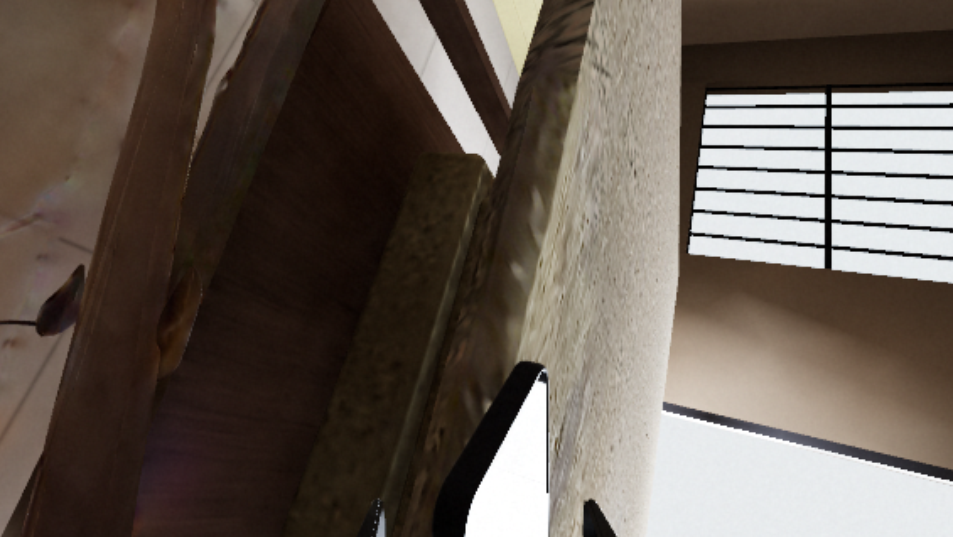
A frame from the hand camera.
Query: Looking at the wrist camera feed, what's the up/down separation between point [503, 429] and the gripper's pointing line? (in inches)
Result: Up 0.4 inches.
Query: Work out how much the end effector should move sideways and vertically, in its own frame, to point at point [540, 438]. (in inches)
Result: Right 1.0 inches, down 0.7 inches.
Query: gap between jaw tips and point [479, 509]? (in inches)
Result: Approx. 0.3 inches.
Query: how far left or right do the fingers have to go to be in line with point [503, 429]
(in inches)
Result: Right 0.3 inches.
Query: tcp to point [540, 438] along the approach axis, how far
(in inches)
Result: Approx. 2.4 inches.
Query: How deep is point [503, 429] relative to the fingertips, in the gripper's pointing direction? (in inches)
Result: Approx. 1.0 inches.
